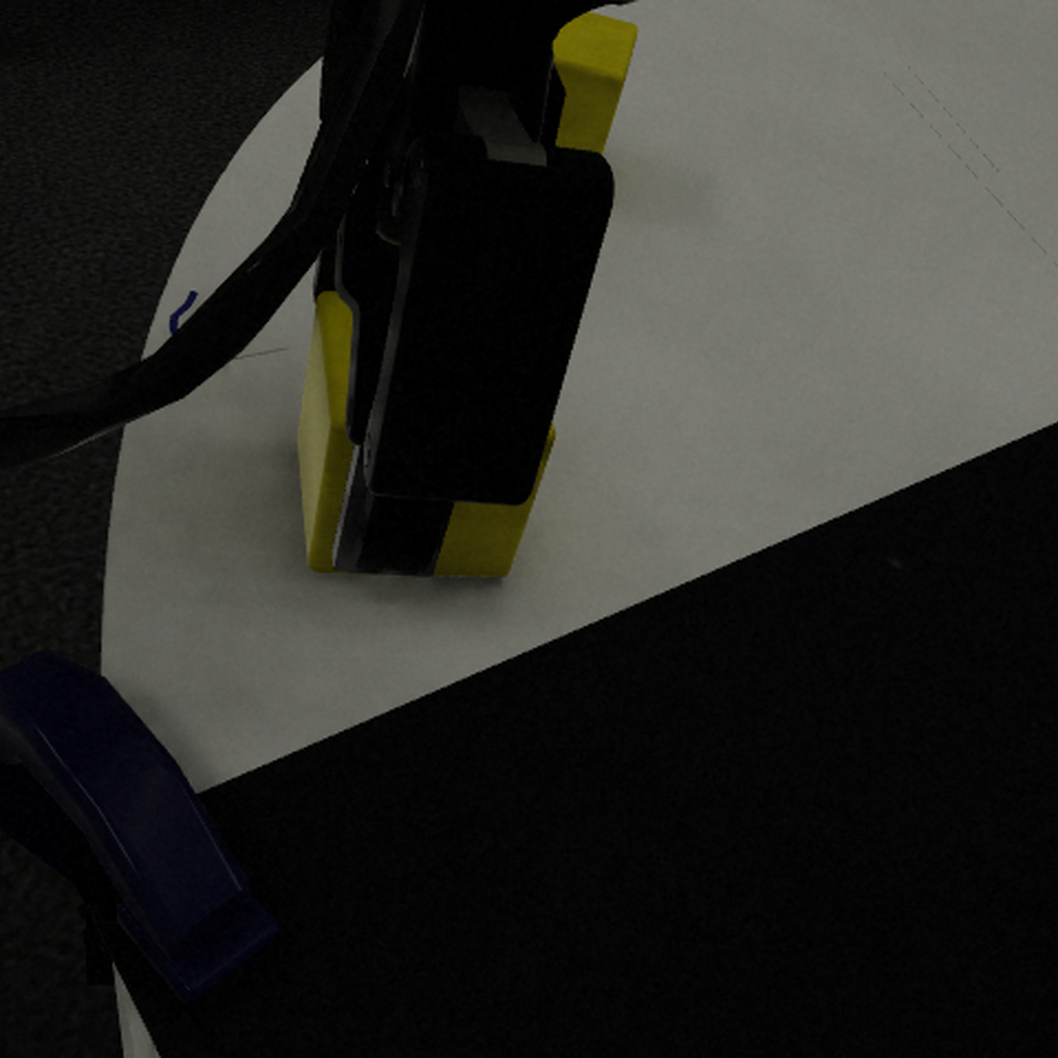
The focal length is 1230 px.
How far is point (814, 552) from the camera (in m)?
0.33
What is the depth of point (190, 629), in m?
0.28
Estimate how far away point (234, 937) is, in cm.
22.1
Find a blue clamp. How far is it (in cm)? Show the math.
Position in the image: (170, 865)
Opposite edges: (4, 669), (209, 995)
Span in pixels = √((209 - 4)² + (995 - 669)²) = 385 px
Actual span ≈ 7.3 cm
Depth = focal length × actual span / span in pixels = 1230 × 7.3 / 385 = 23.3 cm
